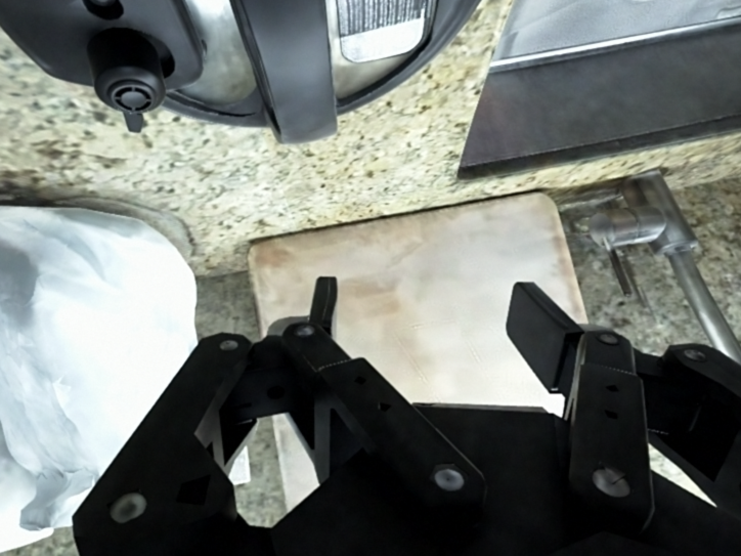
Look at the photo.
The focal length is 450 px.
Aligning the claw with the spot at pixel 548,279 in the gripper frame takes 20.9 centimeters to the right and 14.1 centimeters down.
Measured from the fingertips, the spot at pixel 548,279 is 41.6 centimeters away.
